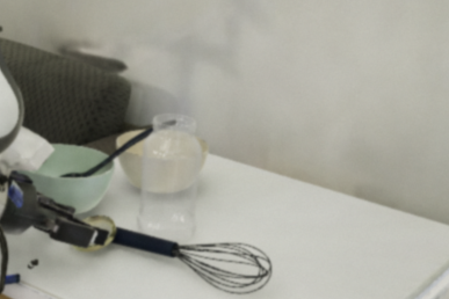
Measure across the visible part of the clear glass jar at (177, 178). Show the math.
True span ≈ 7.9 cm
Opposite edges: (141, 175), (198, 180)
Span in pixels = sqrt((198 - 141)^2 + (180 - 175)^2) = 57 px
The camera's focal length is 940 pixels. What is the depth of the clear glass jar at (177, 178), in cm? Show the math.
Depth = focal length * true span / span in pixels = 940 * 7.9 / 57 = 130.3 cm
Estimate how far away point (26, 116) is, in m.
1.958
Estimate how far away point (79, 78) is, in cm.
196.1
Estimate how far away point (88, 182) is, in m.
1.346
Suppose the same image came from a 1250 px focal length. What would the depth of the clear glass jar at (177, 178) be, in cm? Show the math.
Depth = focal length * true span / span in pixels = 1250 * 7.9 / 57 = 173.2 cm
